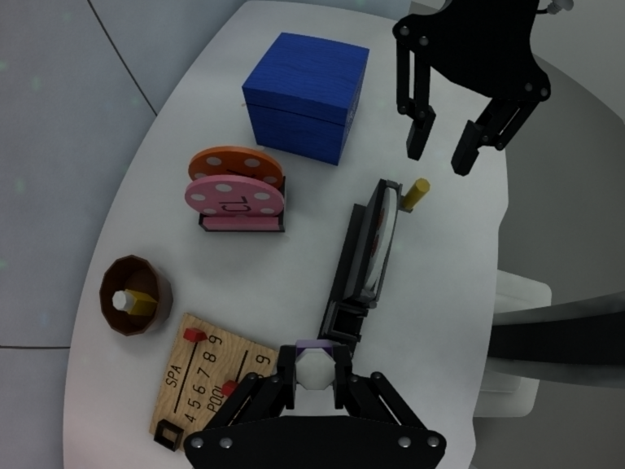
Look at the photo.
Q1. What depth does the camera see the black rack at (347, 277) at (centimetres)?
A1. approximately 31.2 centimetres

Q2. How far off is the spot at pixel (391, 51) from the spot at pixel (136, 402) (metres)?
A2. approximately 0.704 metres

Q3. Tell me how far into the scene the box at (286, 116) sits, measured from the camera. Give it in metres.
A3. approximately 0.293 metres

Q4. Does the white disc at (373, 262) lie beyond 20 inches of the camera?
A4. no

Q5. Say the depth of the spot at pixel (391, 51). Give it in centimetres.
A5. approximately 44.4 centimetres

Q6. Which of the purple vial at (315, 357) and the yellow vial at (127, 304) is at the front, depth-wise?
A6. the purple vial

